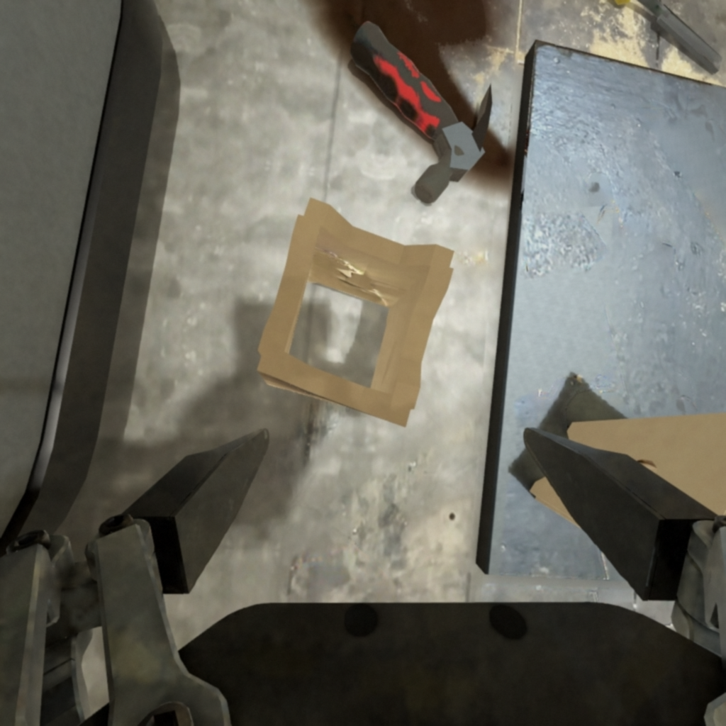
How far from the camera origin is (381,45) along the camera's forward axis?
0.304m

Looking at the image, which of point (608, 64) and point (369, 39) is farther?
point (608, 64)

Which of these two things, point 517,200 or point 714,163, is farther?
point 714,163

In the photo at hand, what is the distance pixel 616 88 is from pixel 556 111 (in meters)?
0.080

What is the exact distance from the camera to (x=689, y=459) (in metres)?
0.196

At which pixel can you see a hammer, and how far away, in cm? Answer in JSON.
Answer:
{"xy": [450, 143], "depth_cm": 31.8}

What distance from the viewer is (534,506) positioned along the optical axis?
1.012 ft

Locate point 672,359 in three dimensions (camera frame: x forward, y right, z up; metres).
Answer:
(0.338, 0.321, 0.003)

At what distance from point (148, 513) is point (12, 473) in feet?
0.611

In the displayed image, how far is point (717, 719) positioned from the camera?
29 mm

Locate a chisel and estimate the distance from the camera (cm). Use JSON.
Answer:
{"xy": [700, 46], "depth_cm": 38.5}

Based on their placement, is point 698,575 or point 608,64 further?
point 608,64

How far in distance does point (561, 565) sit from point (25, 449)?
424 millimetres

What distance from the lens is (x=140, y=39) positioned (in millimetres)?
233

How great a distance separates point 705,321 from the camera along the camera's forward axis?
346mm

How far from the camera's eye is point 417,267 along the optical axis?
166 mm

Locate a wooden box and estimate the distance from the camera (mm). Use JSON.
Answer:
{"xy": [363, 262], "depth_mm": 189}

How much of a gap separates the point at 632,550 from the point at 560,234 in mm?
342

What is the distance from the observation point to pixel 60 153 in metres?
0.185

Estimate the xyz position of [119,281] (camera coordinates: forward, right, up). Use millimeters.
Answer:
(242, -181, 60)
